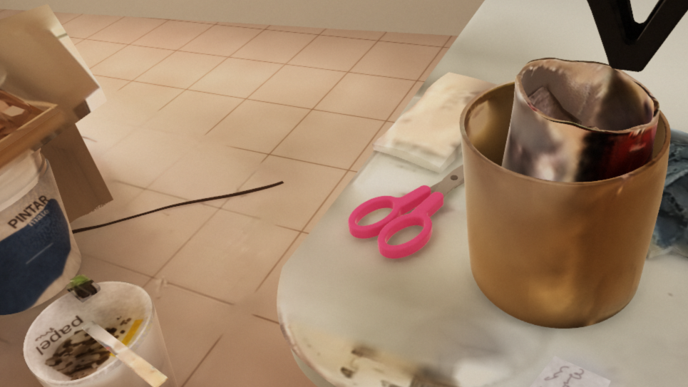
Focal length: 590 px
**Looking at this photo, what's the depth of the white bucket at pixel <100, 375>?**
104.6 centimetres

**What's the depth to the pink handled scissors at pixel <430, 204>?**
43.3 centimetres

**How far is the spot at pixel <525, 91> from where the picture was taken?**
33.9 centimetres

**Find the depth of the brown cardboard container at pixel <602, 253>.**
31.0 centimetres

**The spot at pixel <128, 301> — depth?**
123.1 centimetres

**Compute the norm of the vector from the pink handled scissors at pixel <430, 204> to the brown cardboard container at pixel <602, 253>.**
14.5 centimetres

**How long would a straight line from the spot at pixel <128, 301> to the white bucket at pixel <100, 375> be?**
20.9 centimetres

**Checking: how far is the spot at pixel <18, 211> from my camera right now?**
143.0 centimetres

